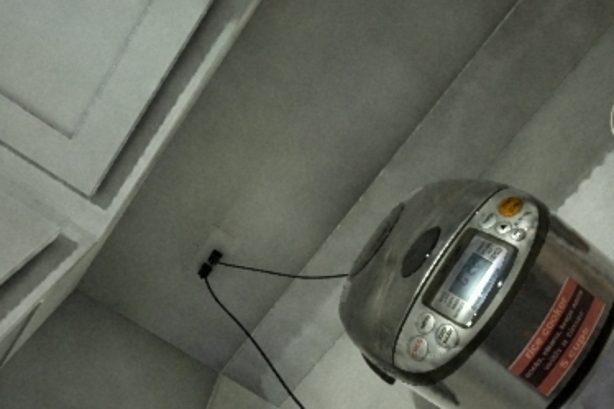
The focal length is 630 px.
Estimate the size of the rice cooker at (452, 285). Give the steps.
Physical span ≈ 27.6 cm
Edge pixels: (366, 241), (602, 362)
Span in the image = √((602 - 366)² + (362 - 241)²) = 265 px
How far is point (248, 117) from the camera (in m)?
1.191
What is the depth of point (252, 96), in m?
1.174
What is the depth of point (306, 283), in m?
1.314
